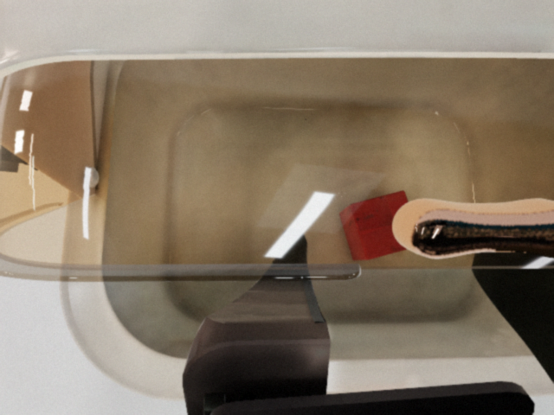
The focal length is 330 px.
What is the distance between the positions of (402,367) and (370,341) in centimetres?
6.2

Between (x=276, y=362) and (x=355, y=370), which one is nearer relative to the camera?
(x=276, y=362)

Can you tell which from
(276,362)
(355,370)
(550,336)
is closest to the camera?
(276,362)

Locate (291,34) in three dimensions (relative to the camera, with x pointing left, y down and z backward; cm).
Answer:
(-0.3, -4.2, -8.1)

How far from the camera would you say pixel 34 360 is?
0.31 metres

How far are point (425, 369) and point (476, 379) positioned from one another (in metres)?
0.03

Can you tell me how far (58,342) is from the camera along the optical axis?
31.2 centimetres

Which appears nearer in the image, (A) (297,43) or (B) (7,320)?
(A) (297,43)

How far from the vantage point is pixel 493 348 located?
0.23 m

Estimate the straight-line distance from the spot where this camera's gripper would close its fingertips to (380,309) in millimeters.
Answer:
215

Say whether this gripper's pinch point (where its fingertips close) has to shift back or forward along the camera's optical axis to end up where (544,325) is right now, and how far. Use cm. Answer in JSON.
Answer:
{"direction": "back", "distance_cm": 3.0}

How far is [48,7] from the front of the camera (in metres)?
0.08

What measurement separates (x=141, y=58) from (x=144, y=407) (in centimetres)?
32.4

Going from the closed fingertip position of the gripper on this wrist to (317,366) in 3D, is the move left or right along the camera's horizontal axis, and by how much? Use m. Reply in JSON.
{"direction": "left", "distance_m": 0.037}

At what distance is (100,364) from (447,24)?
0.21 m

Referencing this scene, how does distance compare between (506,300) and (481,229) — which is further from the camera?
(506,300)

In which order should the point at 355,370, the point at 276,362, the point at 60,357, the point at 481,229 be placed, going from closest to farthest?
the point at 276,362
the point at 481,229
the point at 355,370
the point at 60,357

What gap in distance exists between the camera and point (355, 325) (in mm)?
301

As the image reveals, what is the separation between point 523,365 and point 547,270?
5.05 inches

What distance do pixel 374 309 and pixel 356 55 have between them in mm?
282

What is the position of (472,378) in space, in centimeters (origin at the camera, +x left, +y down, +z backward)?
(-10.8, 9.5, -18.5)

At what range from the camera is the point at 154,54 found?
0.268 ft

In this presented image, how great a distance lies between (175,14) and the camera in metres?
0.08

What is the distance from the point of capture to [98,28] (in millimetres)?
82

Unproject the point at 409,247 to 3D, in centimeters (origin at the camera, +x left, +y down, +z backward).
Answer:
(-3.2, 1.0, -8.1)

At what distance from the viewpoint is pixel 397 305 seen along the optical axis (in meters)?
0.32

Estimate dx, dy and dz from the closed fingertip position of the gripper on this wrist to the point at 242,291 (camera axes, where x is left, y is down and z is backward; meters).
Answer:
(0.076, 0.066, -0.191)
